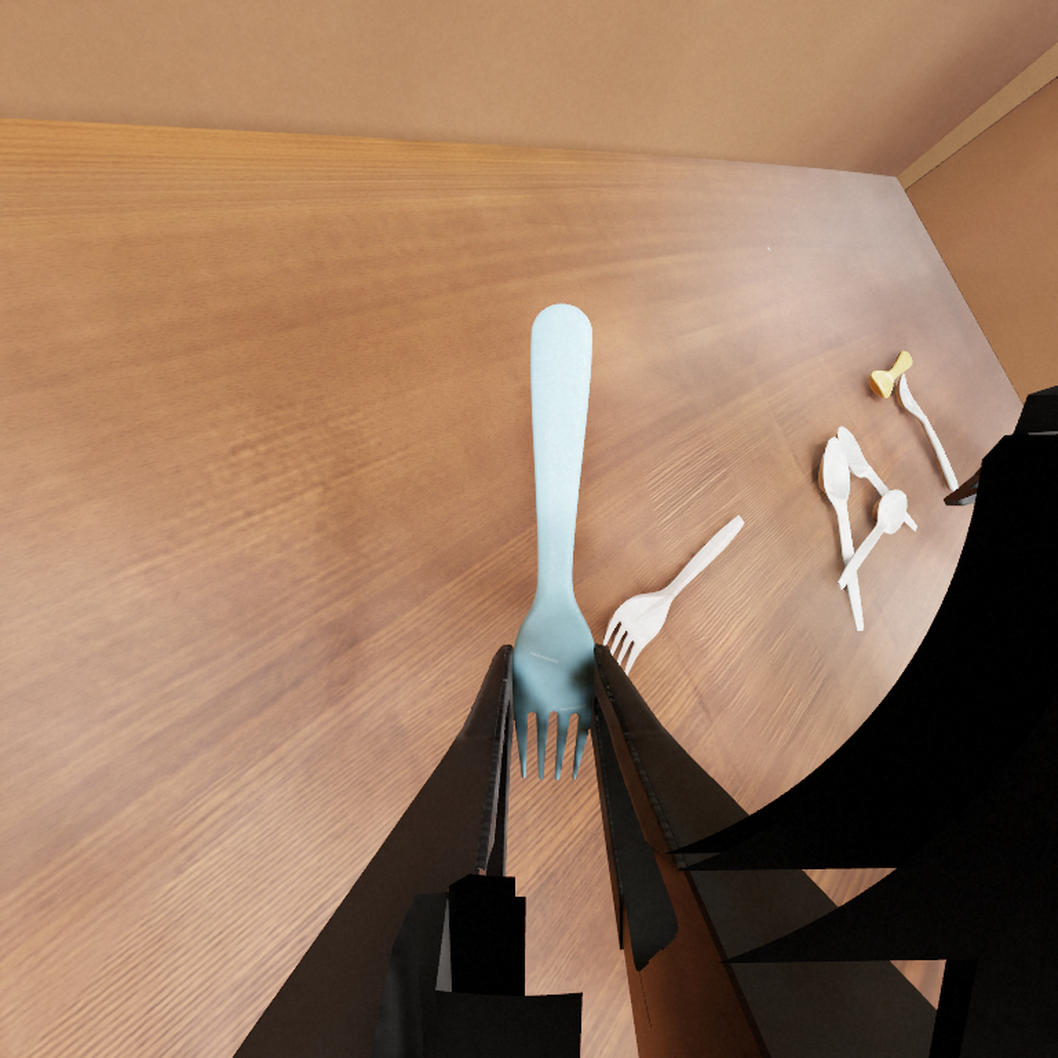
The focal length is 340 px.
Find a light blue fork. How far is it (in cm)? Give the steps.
Position in the image: (561, 351)
Edge pixels: (553, 304), (553, 710)
Size in the image = 710 - 304 = 406 px
Actual size ≈ 13.1 cm
Distance = focal length × actual size / size in the image = 340 × 13.1 / 406 = 11.0 cm
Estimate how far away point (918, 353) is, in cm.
48.5
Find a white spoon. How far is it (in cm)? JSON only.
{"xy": [887, 522], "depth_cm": 31.6}
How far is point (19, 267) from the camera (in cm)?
12.7
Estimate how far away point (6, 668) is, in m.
0.106
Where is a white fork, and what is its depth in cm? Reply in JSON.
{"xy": [649, 612], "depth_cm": 19.7}
